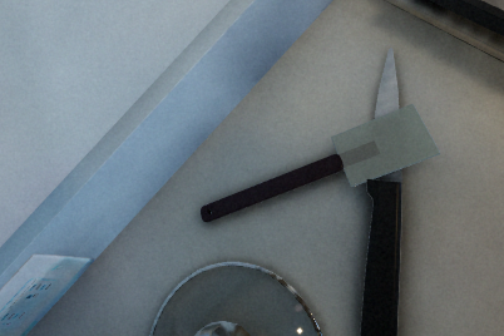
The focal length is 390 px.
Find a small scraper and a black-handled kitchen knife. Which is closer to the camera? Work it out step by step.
Small scraper: pixel (360, 144), depth ~ 37.3 cm
Black-handled kitchen knife: pixel (375, 322), depth ~ 31.3 cm
Depths: 31.3 < 37.3
Answer: black-handled kitchen knife
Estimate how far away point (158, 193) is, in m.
0.444
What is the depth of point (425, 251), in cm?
33.4
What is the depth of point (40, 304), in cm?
41.6
